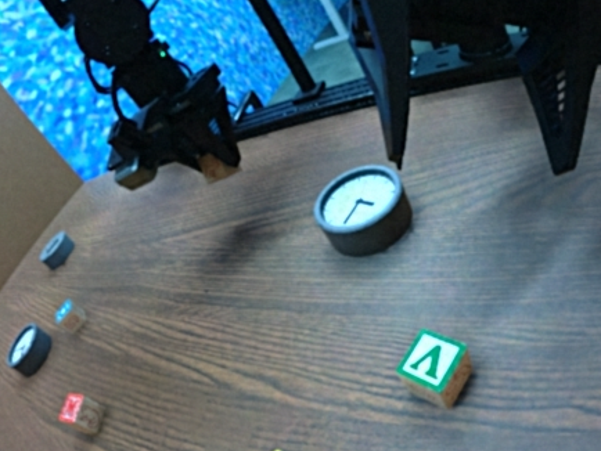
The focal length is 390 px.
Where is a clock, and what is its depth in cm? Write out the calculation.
Pixel: (375, 198)
Opposite edges: (322, 232), (405, 190)
Size in pixels = √((405 − 322)² + (232 − 190)²) = 93 px
Real size ≈ 7.3 cm
Distance from the camera = focal length × real size / size in pixels = 390 × 7.3 / 93 = 30.6 cm
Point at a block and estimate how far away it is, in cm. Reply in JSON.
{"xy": [429, 378], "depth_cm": 17.6}
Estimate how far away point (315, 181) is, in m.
0.411
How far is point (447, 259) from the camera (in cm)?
25.6
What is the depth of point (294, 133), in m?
0.523
